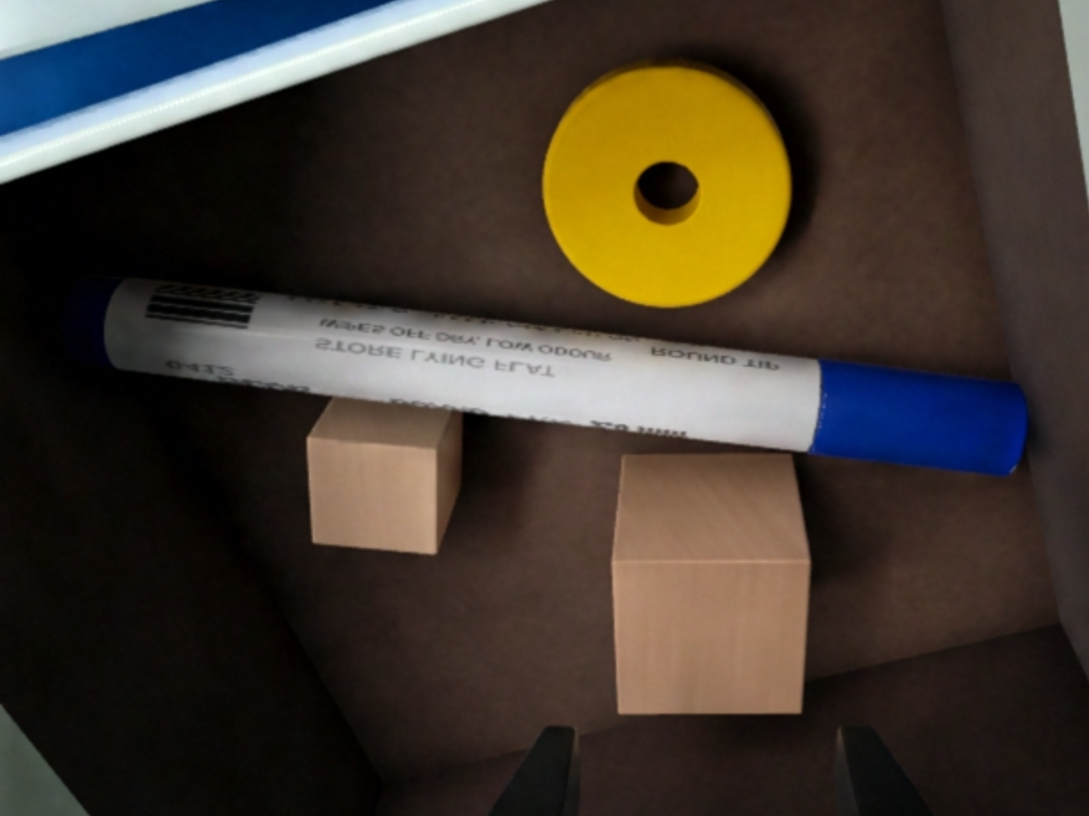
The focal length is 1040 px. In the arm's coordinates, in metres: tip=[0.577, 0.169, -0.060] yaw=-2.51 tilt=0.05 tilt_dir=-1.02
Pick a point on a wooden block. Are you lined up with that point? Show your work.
Wooden block: pixel (743, 595)
Going straight down, the gripper lands at: (704, 616)
Offset right in the image ≈ 0.006 m
Offset up in the image ≈ 0.004 m
Image right, in the arm's axes = (cos(yaw), sin(yaw)) = (cos(-2.51), sin(-2.51)) = (-0.807, -0.590)
Image up, in the arm's axes = (-sin(yaw), cos(yaw)) = (0.590, -0.807)
Move = offset right · image right + offset up · image up = 0.006 · (-0.807, -0.590) + 0.004 · (0.590, -0.807) = (-0.002, -0.007) m
Target = tip + move = (0.577, 0.169) + (-0.002, -0.007) = (0.575, 0.162) m
Length of the move = √((-0.002)² + (-0.007)²) = 0.007 m
Lined up (within 0.02 m)? 0.007 < 0.02, so yes
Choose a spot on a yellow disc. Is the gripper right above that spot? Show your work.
Yellow disc: pixel (602, 182)
Going straight down, the gripper lands at: (704, 616)
Offset right in the image ≈ -0.015 m
Offset up in the image ≈ 0.061 m
Image right, in the arm's axes = (cos(yaw), sin(yaw)) = (cos(-2.51), sin(-2.51)) = (-0.807, -0.590)
Image up, in the arm's axes = (-sin(yaw), cos(yaw)) = (0.590, -0.807)
Move = offset right · image right + offset up · image up = -0.015 · (-0.807, -0.590) + 0.061 · (0.590, -0.807) = (0.048, -0.040) m
Target = tip + move = (0.577, 0.169) + (0.048, -0.040) = (0.625, 0.129) m
Length of the move = √(0.048² + (-0.040)²) = 0.062 m
Lined up (within 0.02 m)? 0.062 ≥ 0.02, so no
